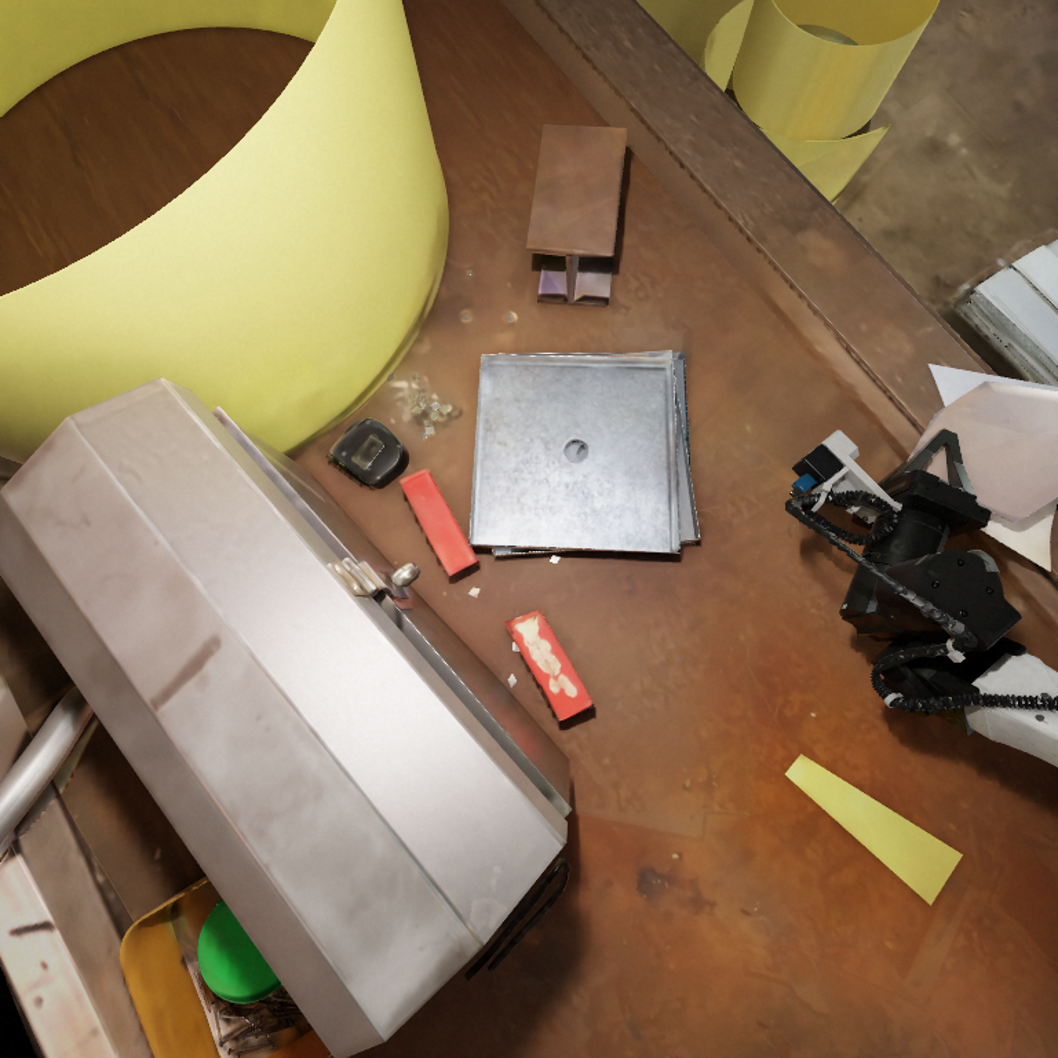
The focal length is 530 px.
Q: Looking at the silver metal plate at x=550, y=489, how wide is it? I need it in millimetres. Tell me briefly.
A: Just about 237 mm.
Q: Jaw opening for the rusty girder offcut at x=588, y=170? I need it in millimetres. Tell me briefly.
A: Something like 97 mm.
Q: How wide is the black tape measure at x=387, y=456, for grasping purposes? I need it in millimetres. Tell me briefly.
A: 83 mm
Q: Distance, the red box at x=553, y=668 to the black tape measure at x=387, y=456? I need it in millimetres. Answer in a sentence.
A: They're about 310 mm apart.
